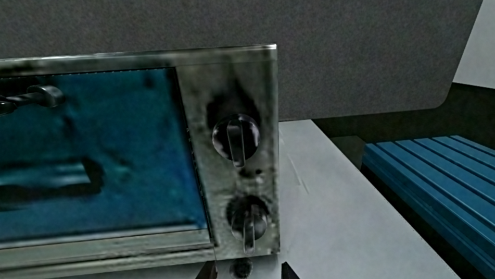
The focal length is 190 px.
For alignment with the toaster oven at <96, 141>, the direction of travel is left.
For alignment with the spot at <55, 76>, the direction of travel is left.
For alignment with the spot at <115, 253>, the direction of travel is left.
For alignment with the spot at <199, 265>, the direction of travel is left.
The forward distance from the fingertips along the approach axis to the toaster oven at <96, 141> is 2.4 centimeters.
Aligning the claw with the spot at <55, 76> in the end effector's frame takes 12.0 centimeters left and 12.2 centimeters up.
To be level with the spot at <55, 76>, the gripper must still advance 1.2 centimeters.
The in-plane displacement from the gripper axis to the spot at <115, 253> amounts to 13.0 centimeters left and 3.2 centimeters down.
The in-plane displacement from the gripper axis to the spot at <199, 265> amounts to 5.9 centimeters left and 6.2 centimeters down.
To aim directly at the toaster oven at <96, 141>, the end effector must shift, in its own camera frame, up.
